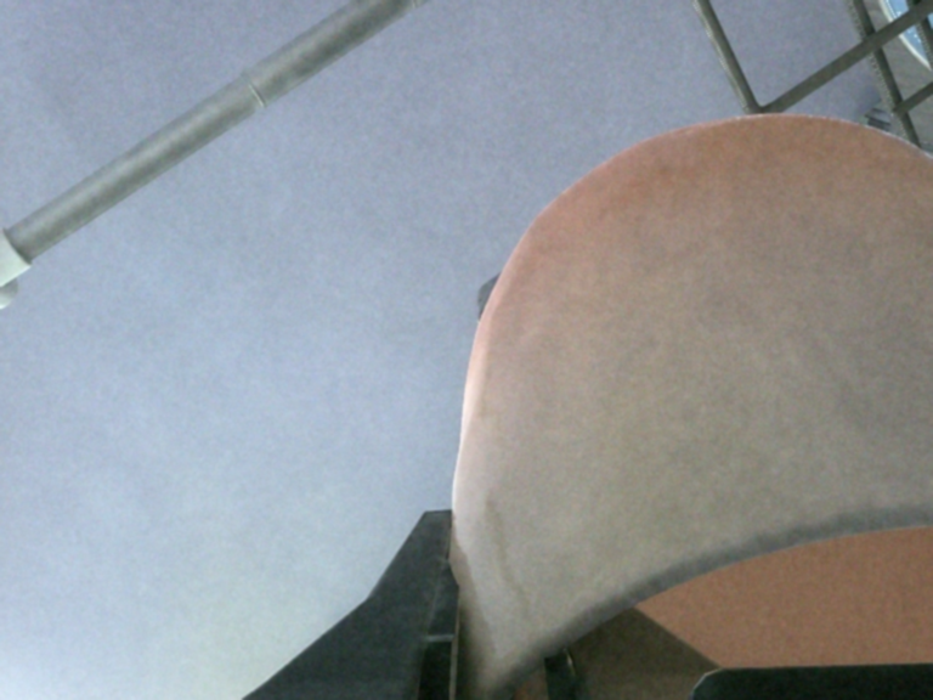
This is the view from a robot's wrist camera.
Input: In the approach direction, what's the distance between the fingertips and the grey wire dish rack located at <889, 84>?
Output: About 10.2 inches along the axis.
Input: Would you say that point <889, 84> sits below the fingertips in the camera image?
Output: Nope.
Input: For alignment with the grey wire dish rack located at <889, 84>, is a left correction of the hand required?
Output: nope
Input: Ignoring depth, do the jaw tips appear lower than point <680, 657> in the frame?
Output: Nope.
